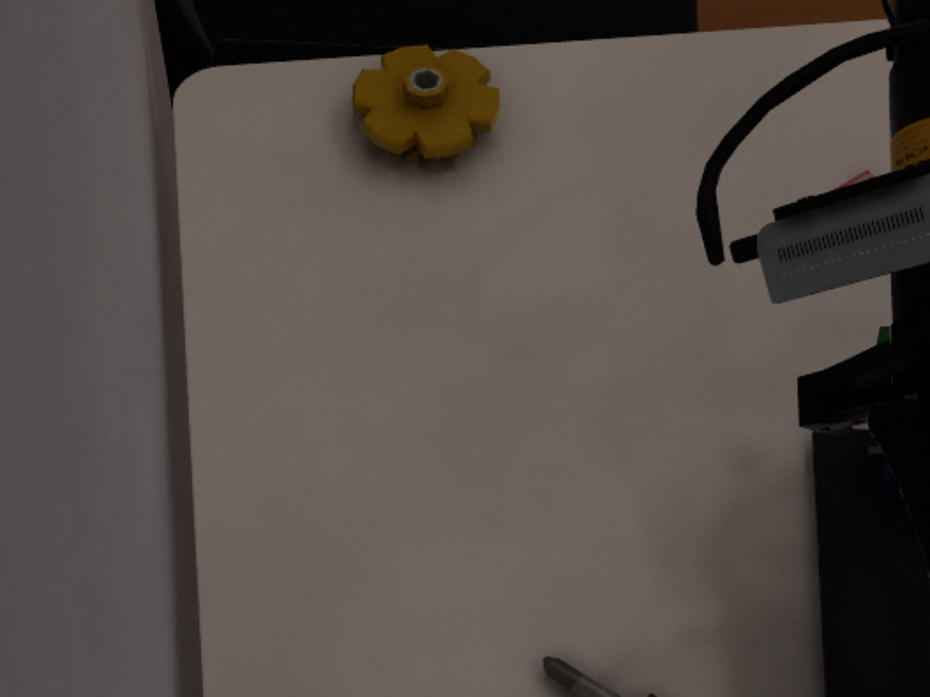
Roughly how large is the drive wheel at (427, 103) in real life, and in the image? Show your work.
Physical size ≈ 8.6 cm
Opposite edges: (353, 98), (499, 109)
Size in the image = √((499 - 353)² + (109 - 98)²) = 146 px
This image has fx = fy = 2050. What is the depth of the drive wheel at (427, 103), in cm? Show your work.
Depth = focal length × physical size / size in the image = 2050 × 8.6 / 146 = 120.8 cm
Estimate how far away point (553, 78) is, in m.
1.270
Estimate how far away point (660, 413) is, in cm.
111.8
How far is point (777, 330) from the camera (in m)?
1.160
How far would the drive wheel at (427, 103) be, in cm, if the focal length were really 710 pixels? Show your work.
Depth = focal length × physical size / size in the image = 710 × 8.6 / 146 = 41.8 cm
